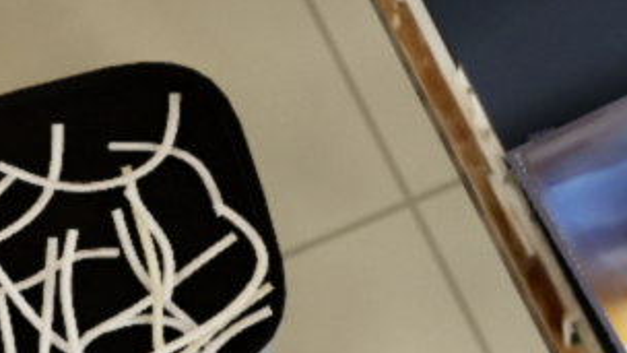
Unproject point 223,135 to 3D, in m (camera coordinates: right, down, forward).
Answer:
(-0.043, -0.020, 2.514)

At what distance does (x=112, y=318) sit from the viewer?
2454mm

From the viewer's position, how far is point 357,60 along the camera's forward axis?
2.971 metres

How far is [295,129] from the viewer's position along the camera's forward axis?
116.29 inches

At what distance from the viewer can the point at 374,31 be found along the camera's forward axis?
297.8cm

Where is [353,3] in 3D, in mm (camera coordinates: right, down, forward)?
(23, -99, 2988)

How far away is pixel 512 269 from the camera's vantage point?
218.6cm

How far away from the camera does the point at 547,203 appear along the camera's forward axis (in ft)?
7.162

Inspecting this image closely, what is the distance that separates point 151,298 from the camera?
8.062ft

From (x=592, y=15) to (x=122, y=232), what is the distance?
0.337m

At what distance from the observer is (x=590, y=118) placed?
2200 millimetres

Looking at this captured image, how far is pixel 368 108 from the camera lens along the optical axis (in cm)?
295.7

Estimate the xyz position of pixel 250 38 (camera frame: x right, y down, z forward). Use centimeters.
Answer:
(-3.6, -7.9, 298.1)
